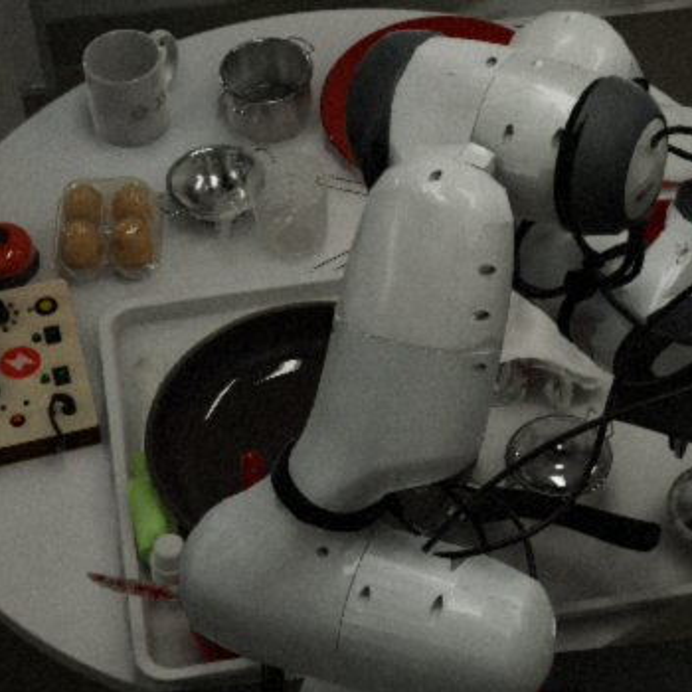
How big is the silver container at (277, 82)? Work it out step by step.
Actual size ≈ 11.2 cm
Edges: (265, 38), (265, 141)
Apparent size = 141 - 38 = 103 px
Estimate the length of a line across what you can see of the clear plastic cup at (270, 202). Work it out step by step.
Actual size ≈ 10.6 cm
Edges: (221, 196), (327, 209)
Apparent size = √((327 - 221)² + (209 - 196)²) = 107 px
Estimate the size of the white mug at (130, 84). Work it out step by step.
Actual size ≈ 12.3 cm
Edges: (130, 30), (130, 148)
Apparent size = 148 - 30 = 118 px
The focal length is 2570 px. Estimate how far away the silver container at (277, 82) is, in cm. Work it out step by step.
Distance = focal length · actual size / apparent size = 2570 · 11.2 / 103 = 279.5 cm
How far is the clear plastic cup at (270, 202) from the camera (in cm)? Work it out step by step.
Distance = focal length · actual size / apparent size = 2570 · 10.6 / 107 = 254.6 cm
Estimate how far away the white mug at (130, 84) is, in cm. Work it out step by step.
Distance = focal length · actual size / apparent size = 2570 · 12.3 / 118 = 267.9 cm
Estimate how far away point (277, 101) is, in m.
2.65
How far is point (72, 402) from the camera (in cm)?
242.4
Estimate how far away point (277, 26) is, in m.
2.82
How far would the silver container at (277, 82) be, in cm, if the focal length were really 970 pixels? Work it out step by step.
Distance = focal length · actual size / apparent size = 970 · 11.2 / 103 = 105.5 cm
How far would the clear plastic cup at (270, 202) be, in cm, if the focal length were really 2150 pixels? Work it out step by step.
Distance = focal length · actual size / apparent size = 2150 · 10.6 / 107 = 213.0 cm
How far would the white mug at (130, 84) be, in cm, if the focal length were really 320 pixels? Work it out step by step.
Distance = focal length · actual size / apparent size = 320 · 12.3 / 118 = 33.4 cm
